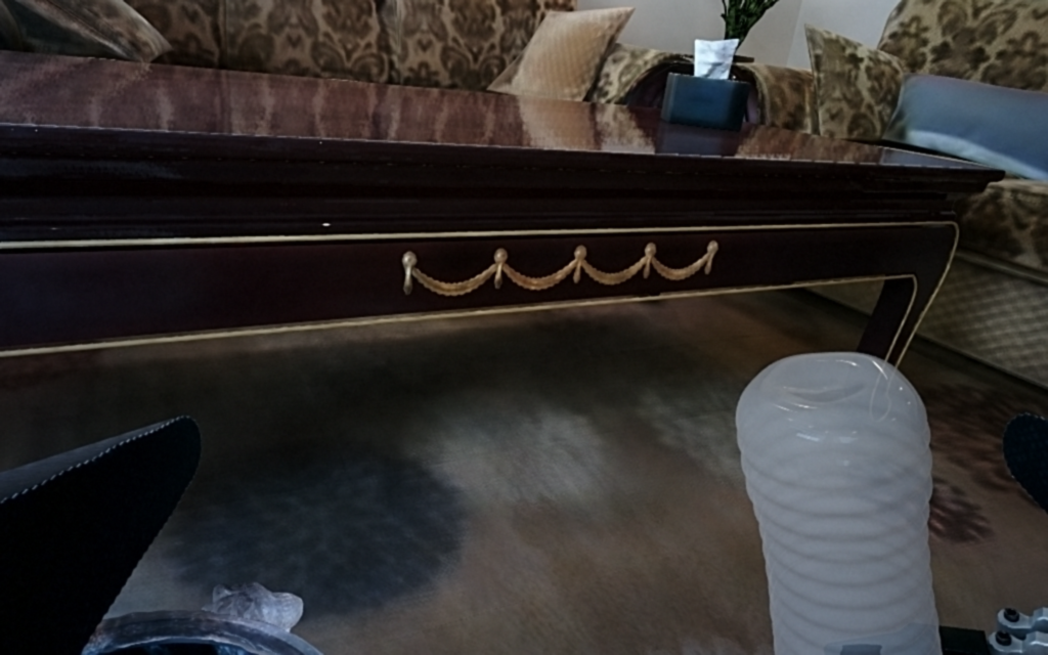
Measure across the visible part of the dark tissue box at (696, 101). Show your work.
True size ~ 16.6 cm
Endpoints: (664, 97), (745, 107)
Apparent size = sqrt((745 - 664)**2 + (107 - 97)**2) = 82 px
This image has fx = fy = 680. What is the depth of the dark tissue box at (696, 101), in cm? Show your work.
Distance from the camera = focal length * true size / apparent size = 680 * 16.6 / 82 = 137.7 cm
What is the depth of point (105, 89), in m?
0.78
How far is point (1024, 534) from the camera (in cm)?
106.5
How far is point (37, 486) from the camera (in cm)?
5.7
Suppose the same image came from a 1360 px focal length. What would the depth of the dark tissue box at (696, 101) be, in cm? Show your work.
Distance from the camera = focal length * true size / apparent size = 1360 * 16.6 / 82 = 275.3 cm
